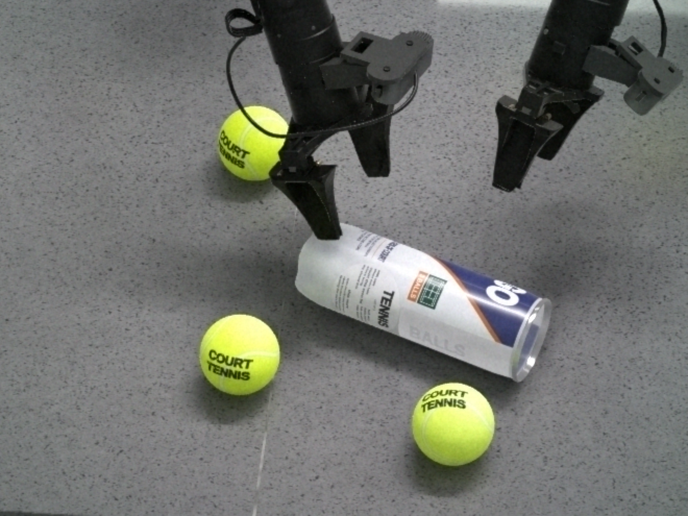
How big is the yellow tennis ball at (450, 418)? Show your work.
Physical size ≈ 6.7 cm
Opposite edges: (435, 387), (472, 461)
Size in the image = √((472 − 435)² + (461 − 387)²) = 83 px
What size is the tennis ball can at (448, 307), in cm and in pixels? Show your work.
Physical size ≈ 22.1 cm
Opposite edges: (301, 250), (542, 344)
Size in the image = √((542 − 301)² + (344 − 250)²) = 259 px
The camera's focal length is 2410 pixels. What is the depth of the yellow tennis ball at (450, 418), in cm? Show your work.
Distance = focal length × physical size / size in the image = 2410 × 6.7 / 83 = 194.5 cm
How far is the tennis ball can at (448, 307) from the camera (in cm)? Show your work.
Distance = focal length × physical size / size in the image = 2410 × 22.1 / 259 = 205.6 cm
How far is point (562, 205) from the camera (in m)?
2.166
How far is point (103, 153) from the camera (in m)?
2.220
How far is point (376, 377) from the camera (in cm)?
204.7
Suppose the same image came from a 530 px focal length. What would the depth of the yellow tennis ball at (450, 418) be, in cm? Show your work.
Distance = focal length × physical size / size in the image = 530 × 6.7 / 83 = 42.8 cm
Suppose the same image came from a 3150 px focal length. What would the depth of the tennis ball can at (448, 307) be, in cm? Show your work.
Distance = focal length × physical size / size in the image = 3150 × 22.1 / 259 = 268.8 cm
